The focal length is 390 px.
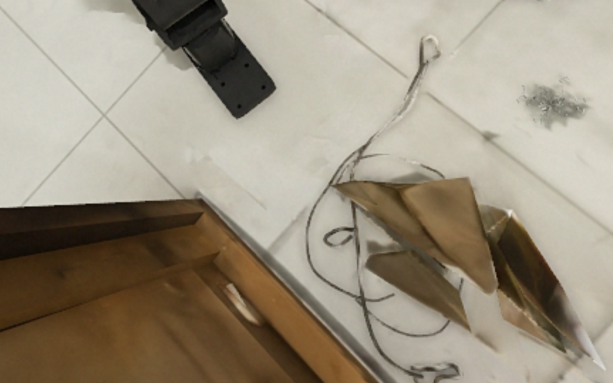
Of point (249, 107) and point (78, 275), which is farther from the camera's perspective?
point (249, 107)

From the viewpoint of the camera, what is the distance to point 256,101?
50.3 centimetres

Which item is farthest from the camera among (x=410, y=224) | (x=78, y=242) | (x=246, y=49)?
(x=246, y=49)

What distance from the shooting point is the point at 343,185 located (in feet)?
1.536

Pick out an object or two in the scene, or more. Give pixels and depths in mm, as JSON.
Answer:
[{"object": "grey wire", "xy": [356, 161], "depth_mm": 474}]

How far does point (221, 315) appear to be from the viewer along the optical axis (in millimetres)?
379

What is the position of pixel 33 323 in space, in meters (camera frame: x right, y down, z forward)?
(-0.168, 0.081, 0.237)

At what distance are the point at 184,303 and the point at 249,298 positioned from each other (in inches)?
3.80

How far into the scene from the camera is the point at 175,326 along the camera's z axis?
32.3 cm

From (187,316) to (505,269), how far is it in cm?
33.6

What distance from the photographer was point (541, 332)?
1.379 ft

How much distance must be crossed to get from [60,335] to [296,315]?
233mm

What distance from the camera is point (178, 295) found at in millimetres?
357

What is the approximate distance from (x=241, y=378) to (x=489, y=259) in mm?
245

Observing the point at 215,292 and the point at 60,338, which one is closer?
the point at 60,338

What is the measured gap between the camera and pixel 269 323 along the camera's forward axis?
428mm

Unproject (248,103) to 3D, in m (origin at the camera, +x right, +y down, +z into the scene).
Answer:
(-0.076, -0.115, 0.504)

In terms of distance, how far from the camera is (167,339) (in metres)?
0.305
